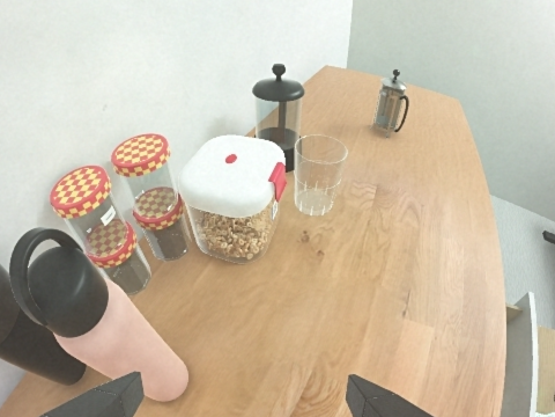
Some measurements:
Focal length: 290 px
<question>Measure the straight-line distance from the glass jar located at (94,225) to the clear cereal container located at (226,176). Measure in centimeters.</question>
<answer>18 centimeters</answer>
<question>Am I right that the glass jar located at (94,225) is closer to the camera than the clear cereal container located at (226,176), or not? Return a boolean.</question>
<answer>true</answer>
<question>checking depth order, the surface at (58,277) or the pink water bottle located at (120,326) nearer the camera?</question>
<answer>the surface at (58,277)</answer>
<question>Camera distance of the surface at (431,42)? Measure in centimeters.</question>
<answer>135 centimeters</answer>
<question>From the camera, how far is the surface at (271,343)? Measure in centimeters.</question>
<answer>35 centimeters</answer>
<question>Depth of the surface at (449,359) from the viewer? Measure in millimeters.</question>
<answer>327 millimeters</answer>
